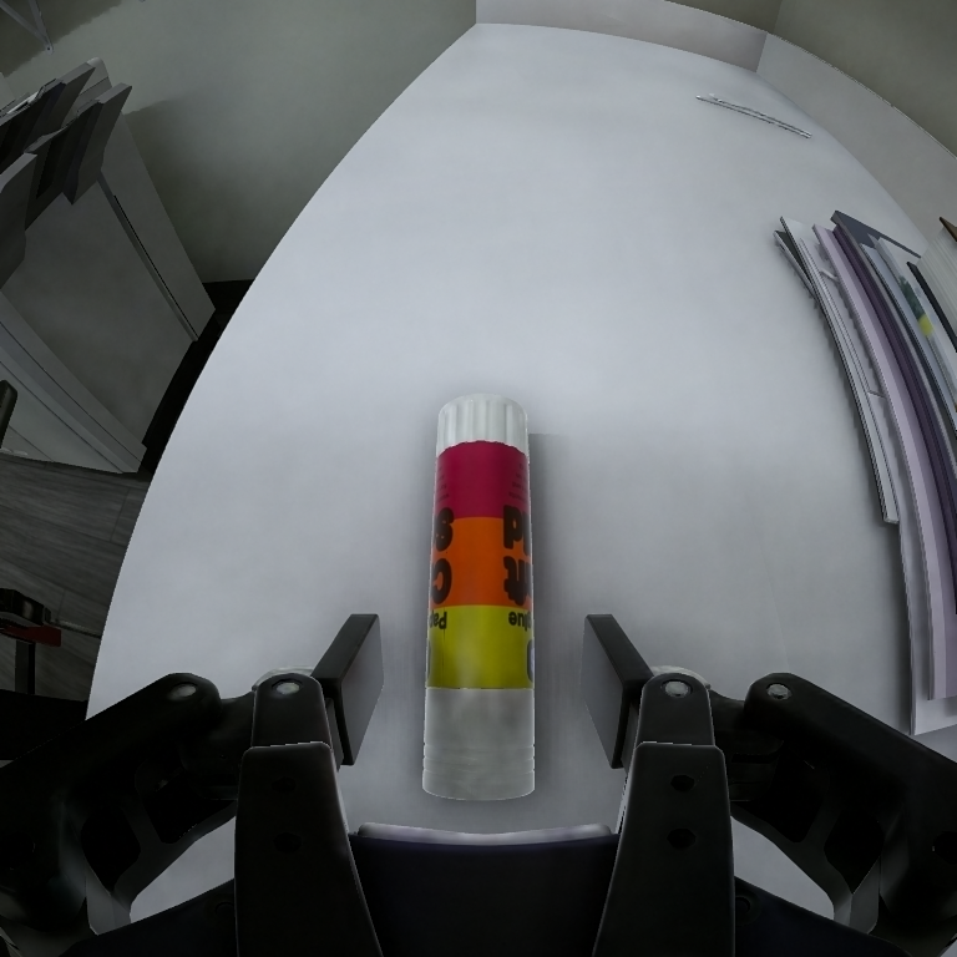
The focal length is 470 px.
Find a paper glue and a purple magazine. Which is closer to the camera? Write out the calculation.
Paper glue: pixel (472, 429), depth ≈ 13.8 cm
Purple magazine: pixel (894, 335), depth ≈ 16.3 cm
Comparison: 13.8 < 16.3
Closer: paper glue
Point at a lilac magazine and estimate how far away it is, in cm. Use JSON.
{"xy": [884, 366], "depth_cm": 16.1}
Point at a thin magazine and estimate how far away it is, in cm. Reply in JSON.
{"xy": [882, 274], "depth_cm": 17.2}
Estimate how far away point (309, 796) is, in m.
0.040
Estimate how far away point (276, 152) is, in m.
0.928
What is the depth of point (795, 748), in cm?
6.0
